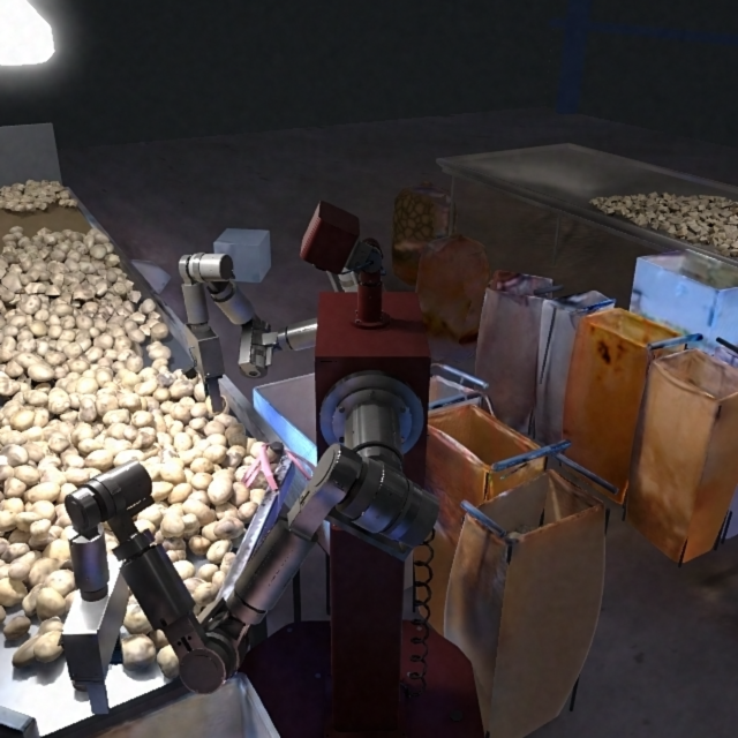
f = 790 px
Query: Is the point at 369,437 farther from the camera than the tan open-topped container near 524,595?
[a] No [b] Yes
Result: [a] No
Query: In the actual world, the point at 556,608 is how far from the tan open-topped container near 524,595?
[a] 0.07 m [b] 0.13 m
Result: [b] 0.13 m
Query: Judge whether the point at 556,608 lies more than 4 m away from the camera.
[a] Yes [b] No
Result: [b] No
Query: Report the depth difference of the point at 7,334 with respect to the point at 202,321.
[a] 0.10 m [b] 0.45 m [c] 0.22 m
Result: [b] 0.45 m
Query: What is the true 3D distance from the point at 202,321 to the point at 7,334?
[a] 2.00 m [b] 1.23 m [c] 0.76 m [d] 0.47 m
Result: [c] 0.76 m
